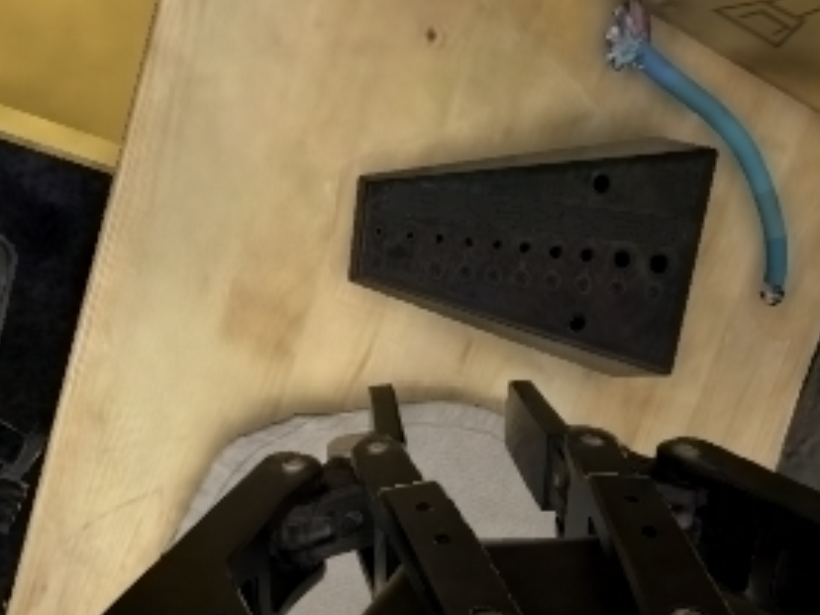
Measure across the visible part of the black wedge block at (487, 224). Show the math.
Real size ≈ 19.7 cm
Edges: (356, 197), (695, 268)
Apparent size = √((695 − 356)² + (268 − 197)²) = 346 px
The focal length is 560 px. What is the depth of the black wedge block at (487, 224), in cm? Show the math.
Distance = focal length × real size ÷ apparent size = 560 × 19.7 ÷ 346 = 31.9 cm
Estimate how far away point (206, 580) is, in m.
0.09
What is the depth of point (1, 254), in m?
0.36
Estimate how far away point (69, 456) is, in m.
0.29
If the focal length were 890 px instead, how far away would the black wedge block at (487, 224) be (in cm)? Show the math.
Distance = focal length × real size ÷ apparent size = 890 × 19.7 ÷ 346 = 50.7 cm
